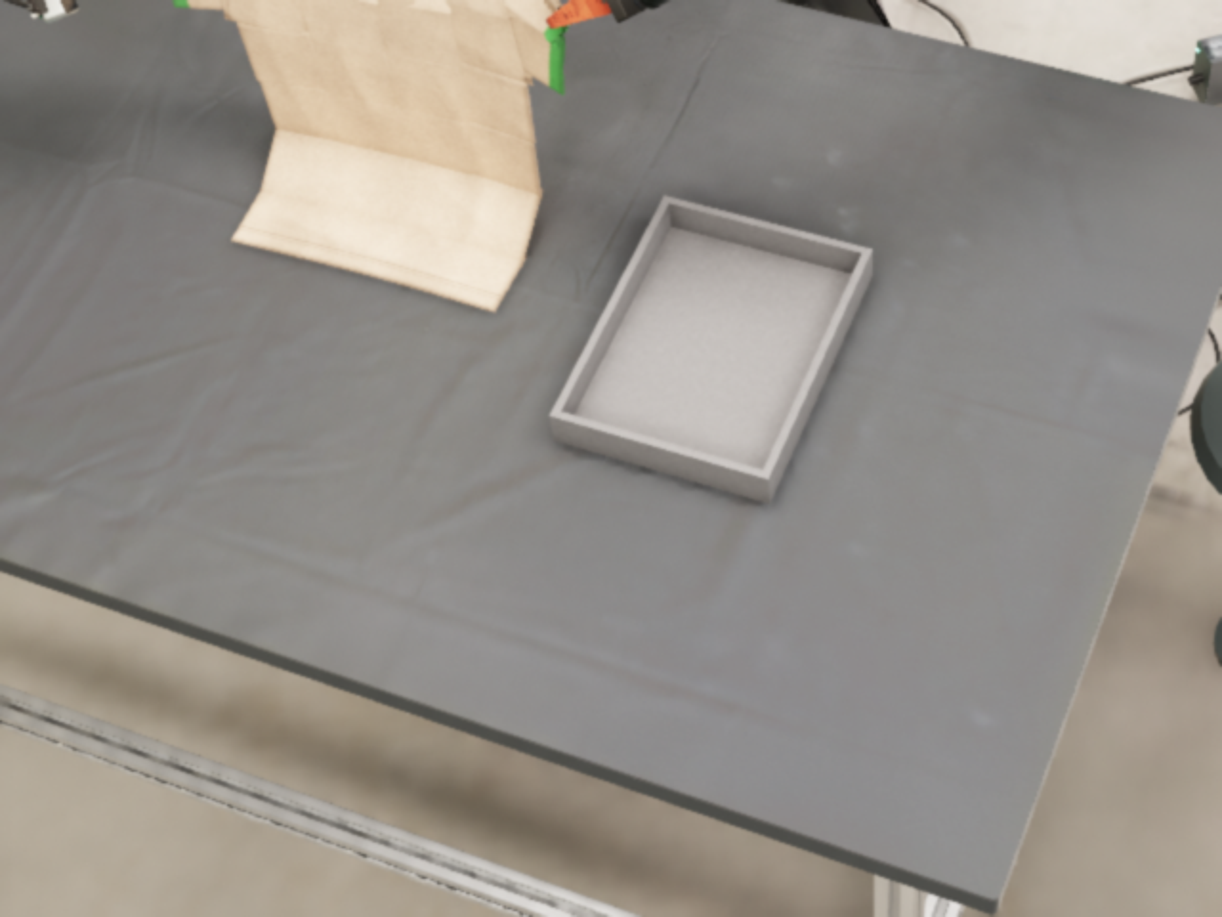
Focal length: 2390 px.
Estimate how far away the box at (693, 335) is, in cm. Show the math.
Real size: about 22.0 cm
Opposite edges: (611, 298), (818, 392)
Size in the image = sqrt((818 - 611)^2 + (392 - 298)^2) = 227 px
Depth = focal length * real size / size in the image = 2390 * 22.0 / 227 = 231.6 cm
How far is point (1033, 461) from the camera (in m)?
2.149
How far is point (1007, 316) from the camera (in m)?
2.246
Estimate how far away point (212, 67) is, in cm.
252.8
